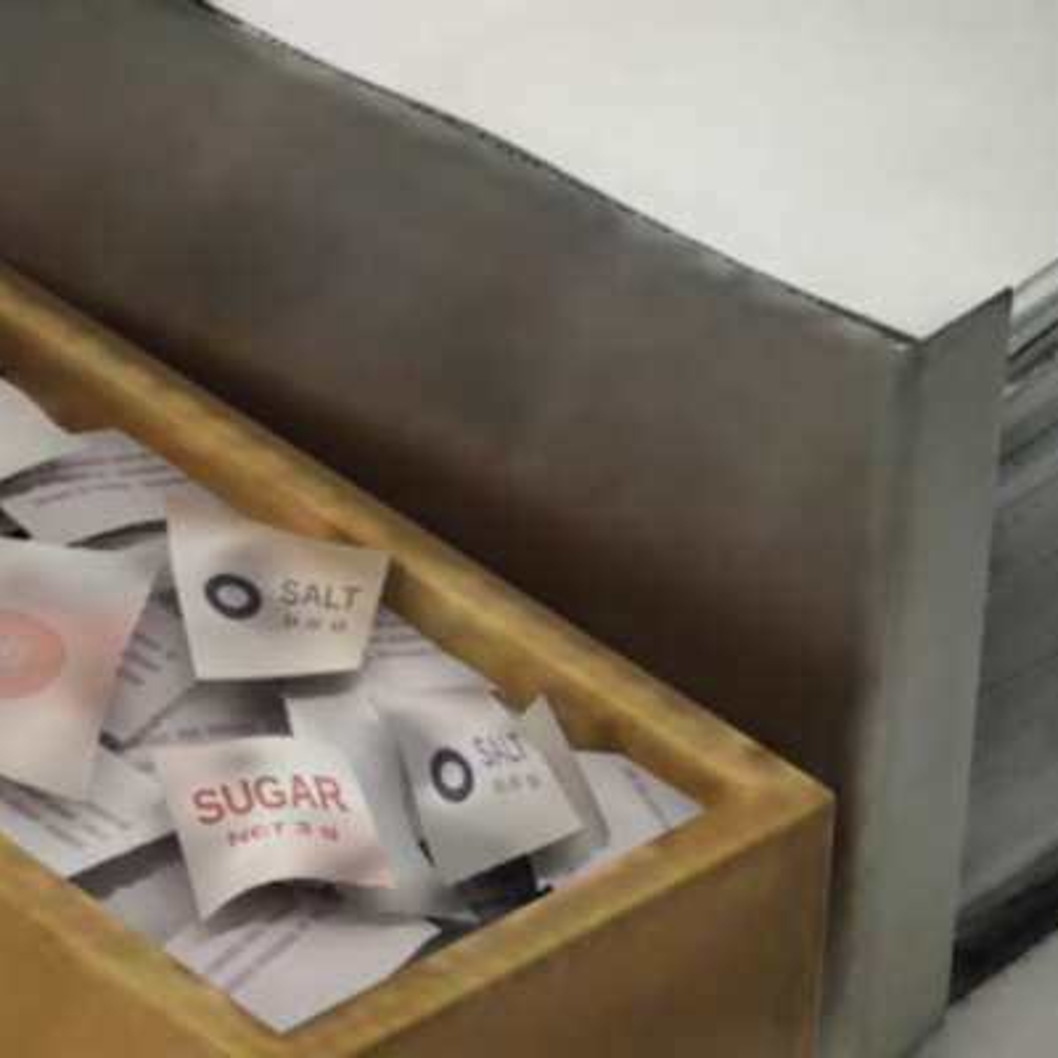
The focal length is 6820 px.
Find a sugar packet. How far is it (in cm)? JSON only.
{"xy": [263, 829], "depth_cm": 79.6}
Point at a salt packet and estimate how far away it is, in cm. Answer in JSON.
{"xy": [302, 617], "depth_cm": 83.6}
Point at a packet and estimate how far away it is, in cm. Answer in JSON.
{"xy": [17, 633], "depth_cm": 83.0}
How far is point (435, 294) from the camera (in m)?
0.85
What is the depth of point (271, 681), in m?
0.83
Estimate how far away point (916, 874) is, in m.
0.85
